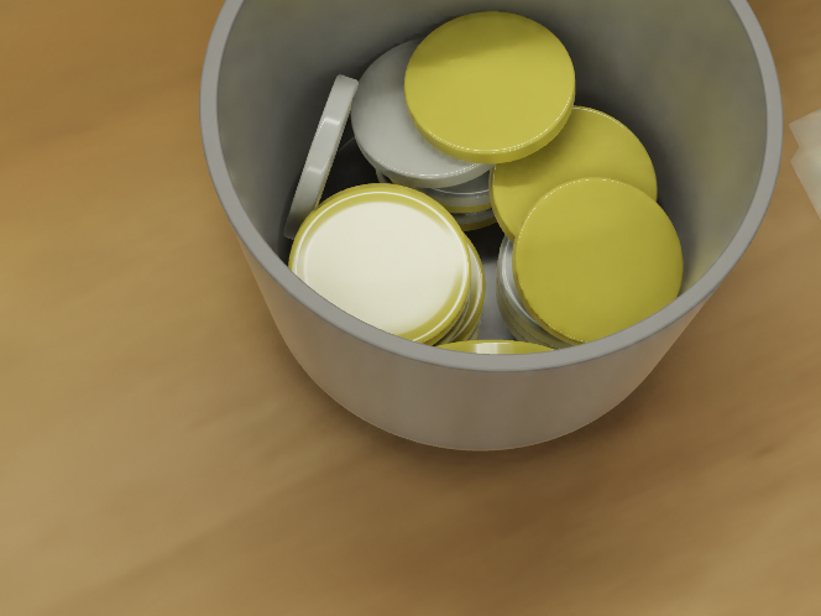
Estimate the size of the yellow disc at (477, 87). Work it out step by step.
Physical span ≈ 2.9 cm
Edges: (404, 87), (574, 87)
Span in the image = 574 − 404 = 170 px
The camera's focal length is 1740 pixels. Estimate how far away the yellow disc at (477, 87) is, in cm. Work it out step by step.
Distance = focal length × physical span / span in the image = 1740 × 2.9 / 170 = 29.7 cm
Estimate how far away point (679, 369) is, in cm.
30.5
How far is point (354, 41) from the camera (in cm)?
29.6
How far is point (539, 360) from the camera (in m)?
0.240
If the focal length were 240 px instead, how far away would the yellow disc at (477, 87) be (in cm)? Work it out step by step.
Distance = focal length × physical span / span in the image = 240 × 2.9 / 170 = 4.1 cm
